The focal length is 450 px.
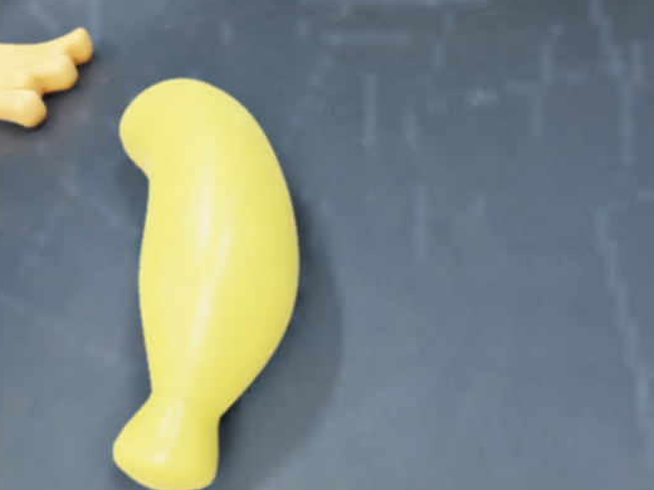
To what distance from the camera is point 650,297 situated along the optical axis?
0.09 m

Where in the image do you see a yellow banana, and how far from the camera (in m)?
(235, 270), 0.069 m

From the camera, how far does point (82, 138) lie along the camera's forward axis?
137mm

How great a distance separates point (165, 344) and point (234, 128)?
4.2 centimetres

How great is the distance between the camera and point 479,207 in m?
0.11

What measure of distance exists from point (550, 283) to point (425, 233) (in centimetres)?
2.2

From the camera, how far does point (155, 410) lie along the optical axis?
0.07m

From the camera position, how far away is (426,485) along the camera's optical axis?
7.8 centimetres

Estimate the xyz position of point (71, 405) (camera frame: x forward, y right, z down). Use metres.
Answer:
(0.086, -0.054, 0.033)

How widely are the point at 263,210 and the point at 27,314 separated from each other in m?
0.07

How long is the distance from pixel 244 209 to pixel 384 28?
0.11 meters

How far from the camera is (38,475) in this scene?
79mm

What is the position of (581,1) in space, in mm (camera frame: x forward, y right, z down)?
(145, 67, -70)

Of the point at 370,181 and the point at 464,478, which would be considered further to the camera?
the point at 370,181

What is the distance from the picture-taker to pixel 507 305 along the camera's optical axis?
0.09 m

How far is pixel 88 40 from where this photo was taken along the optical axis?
163 millimetres
